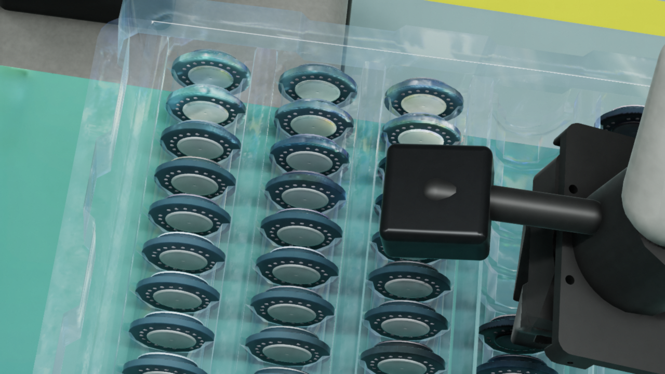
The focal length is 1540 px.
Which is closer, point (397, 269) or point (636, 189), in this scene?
point (636, 189)

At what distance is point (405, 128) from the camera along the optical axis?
755mm

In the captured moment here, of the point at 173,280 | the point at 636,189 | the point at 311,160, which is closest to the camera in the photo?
the point at 636,189

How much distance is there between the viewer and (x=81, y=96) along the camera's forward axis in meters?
0.782

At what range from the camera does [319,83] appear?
76.1 cm

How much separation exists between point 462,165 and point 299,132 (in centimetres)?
18.4

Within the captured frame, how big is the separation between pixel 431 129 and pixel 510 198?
0.163m

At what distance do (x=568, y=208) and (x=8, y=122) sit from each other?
312 mm

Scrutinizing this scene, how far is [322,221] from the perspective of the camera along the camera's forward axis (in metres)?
0.721

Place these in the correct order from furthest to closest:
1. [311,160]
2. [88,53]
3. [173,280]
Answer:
[88,53] > [311,160] > [173,280]

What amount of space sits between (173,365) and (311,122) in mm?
146

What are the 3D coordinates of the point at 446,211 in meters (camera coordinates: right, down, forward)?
(0.044, 0.009, 0.590)

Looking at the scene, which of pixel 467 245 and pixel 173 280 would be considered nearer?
pixel 467 245

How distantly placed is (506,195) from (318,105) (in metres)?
0.172

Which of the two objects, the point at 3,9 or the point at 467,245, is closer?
the point at 467,245

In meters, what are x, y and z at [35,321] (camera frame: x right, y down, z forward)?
(-0.141, 0.064, 0.730)

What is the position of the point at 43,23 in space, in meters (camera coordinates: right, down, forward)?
(-0.260, -0.148, 1.386)

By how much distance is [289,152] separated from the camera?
747 millimetres

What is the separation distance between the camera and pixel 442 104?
76.8 cm

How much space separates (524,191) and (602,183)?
5.2cm

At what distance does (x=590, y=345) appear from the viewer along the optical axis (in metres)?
0.604

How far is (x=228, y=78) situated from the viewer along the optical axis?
2.512 ft

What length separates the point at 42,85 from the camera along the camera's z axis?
783mm
